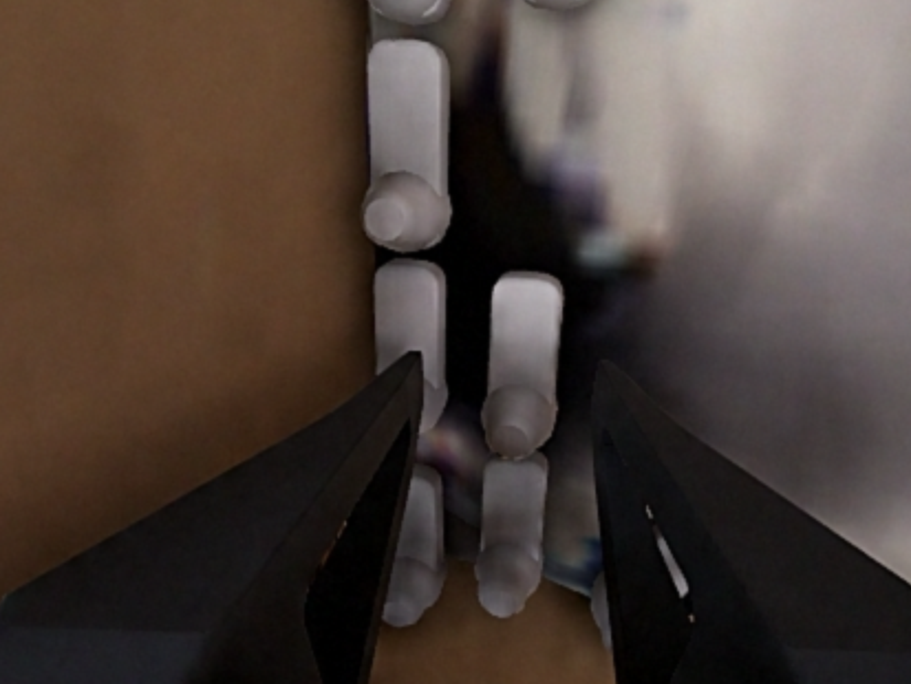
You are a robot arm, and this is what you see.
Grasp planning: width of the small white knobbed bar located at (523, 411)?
1.7 centimetres

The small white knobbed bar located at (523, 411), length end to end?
4.5 centimetres

